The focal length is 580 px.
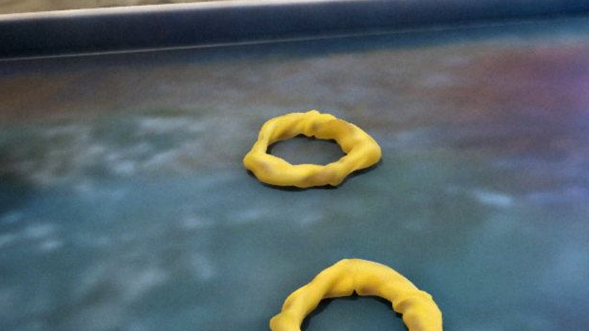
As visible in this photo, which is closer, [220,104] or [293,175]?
[293,175]

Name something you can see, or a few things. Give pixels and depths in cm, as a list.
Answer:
- dough ring [364,157]: 27.5 cm

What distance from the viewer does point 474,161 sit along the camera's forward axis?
0.940 feet

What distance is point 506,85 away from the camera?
0.350 m

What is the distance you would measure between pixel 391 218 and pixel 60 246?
141 mm

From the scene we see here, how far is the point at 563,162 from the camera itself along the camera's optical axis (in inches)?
11.21

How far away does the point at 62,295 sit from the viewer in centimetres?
21.9

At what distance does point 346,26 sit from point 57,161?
0.220m

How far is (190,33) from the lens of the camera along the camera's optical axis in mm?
399

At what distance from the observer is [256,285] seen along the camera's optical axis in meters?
0.222

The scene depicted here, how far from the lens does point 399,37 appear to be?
412mm

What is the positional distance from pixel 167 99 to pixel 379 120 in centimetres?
12.5

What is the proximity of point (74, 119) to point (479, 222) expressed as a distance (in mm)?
223

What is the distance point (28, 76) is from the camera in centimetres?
37.0

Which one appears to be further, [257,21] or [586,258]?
[257,21]

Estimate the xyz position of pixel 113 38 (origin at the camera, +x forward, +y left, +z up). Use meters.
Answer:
(0.393, 0.123, 0.086)

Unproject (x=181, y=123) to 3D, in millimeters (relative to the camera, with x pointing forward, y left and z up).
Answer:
(320, 62, 23)

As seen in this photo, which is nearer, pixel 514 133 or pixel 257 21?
pixel 514 133
